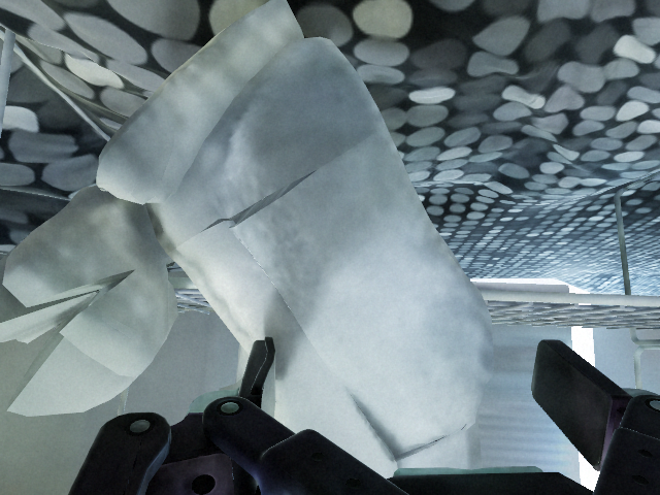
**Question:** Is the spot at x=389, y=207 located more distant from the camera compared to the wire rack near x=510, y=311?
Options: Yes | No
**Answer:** No

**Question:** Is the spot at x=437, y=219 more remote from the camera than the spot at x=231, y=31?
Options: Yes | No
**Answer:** Yes

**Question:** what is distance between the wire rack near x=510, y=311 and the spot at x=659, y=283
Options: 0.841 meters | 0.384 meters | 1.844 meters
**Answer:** 0.841 meters

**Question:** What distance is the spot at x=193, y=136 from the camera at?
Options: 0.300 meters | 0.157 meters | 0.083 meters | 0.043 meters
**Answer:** 0.157 meters

